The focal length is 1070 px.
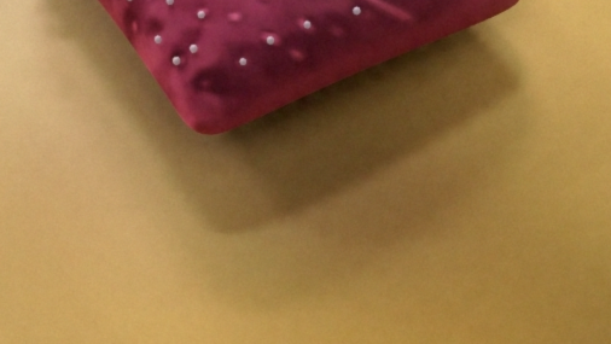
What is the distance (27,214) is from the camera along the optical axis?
234 mm

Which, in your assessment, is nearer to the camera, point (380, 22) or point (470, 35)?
point (380, 22)

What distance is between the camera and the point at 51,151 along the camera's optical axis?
0.242 metres

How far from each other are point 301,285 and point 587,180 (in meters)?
0.072

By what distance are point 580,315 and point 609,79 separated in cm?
6.4

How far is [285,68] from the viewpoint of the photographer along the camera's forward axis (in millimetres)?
227

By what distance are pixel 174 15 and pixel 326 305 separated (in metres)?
0.070

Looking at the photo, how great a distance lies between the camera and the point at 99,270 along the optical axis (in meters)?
0.228

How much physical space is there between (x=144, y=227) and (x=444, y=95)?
7.8cm

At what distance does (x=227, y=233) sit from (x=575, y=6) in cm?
10.9

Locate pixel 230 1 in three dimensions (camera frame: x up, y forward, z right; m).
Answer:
(0.036, 0.224, -0.016)

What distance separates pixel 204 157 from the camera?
0.798 feet

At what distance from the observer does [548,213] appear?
24.2 centimetres

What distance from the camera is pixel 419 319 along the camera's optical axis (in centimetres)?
22.7

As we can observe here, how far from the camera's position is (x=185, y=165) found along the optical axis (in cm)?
24.2

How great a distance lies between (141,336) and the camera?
0.728ft

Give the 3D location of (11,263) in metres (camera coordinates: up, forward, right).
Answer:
(-0.019, 0.228, -0.062)

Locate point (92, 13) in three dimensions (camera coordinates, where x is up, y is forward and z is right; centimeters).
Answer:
(3.9, 26.1, -5.2)

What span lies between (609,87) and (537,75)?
1.8cm
